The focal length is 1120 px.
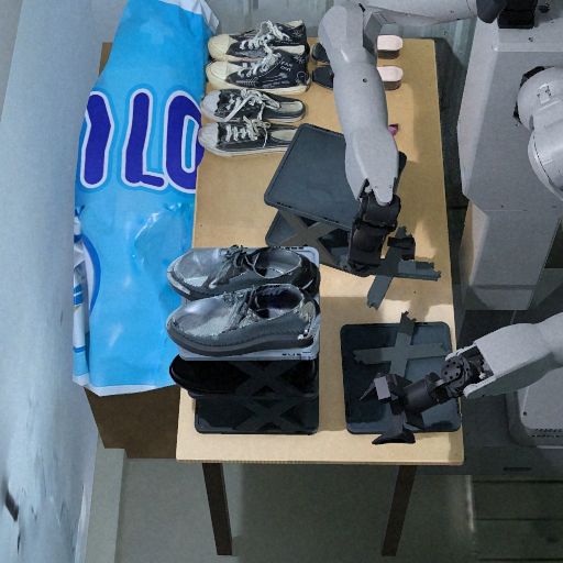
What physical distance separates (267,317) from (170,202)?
0.734 m

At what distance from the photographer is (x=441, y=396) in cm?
209.5

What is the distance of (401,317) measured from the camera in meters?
2.522

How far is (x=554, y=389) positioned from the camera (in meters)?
2.830

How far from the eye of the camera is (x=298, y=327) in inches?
81.89

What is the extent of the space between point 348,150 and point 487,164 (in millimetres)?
280

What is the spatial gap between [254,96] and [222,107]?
87mm

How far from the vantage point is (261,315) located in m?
2.106

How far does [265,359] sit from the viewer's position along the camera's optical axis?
2112mm

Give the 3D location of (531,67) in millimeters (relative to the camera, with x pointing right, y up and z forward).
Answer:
(434, 371, 1944)

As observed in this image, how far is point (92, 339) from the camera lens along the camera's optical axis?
266.3 centimetres

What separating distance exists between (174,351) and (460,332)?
2.355 feet

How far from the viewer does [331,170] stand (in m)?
2.550

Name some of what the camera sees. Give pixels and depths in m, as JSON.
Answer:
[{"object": "tall black shoe rack", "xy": [252, 407], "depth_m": 2.288}, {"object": "black low-top sneaker", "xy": [223, 141], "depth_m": 2.773}, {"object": "black high top sneaker", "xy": [291, 74], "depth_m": 2.855}, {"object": "black leather shoe", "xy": [189, 326], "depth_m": 2.090}]

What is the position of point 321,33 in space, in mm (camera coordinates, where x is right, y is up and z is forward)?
(85, 524, 2367)

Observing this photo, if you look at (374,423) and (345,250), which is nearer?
(374,423)

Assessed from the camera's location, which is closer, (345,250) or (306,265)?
(306,265)

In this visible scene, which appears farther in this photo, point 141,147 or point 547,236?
point 141,147
